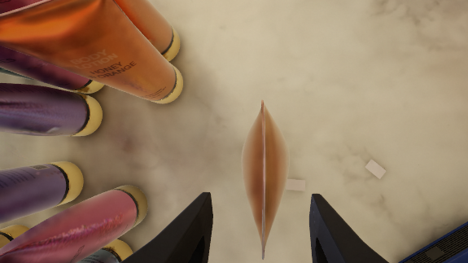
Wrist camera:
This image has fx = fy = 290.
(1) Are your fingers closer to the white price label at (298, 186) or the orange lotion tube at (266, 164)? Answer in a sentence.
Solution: The closer one is the orange lotion tube.
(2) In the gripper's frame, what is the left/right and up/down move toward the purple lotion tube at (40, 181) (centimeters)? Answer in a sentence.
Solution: The sideways and vertical offset from the gripper's axis to the purple lotion tube at (40, 181) is 20.9 centimetres left and 10.0 centimetres down.
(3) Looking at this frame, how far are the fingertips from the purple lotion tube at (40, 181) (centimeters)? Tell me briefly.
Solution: Something like 26.3 centimetres.
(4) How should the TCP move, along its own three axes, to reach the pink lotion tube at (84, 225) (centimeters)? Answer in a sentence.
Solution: That's 12.8 centimetres left, 8.6 centimetres down and 6.4 centimetres forward.
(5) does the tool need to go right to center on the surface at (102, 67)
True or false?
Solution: False.
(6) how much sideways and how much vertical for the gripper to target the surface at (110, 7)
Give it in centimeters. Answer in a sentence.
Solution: Shift 8.6 centimetres left and 5.7 centimetres up.
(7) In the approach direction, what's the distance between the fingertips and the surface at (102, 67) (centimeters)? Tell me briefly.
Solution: Around 11.3 centimetres forward.
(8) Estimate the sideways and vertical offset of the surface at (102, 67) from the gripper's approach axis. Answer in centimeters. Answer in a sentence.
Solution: To line the gripper up with the surface at (102, 67) in its own frame, it should move 11.3 centimetres left and 1.5 centimetres up.
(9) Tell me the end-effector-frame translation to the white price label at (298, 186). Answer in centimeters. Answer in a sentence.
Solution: Measured from the fingertips in the gripper's own frame, the white price label at (298, 186) lies 3.8 centimetres right, 14.4 centimetres down and 17.4 centimetres forward.
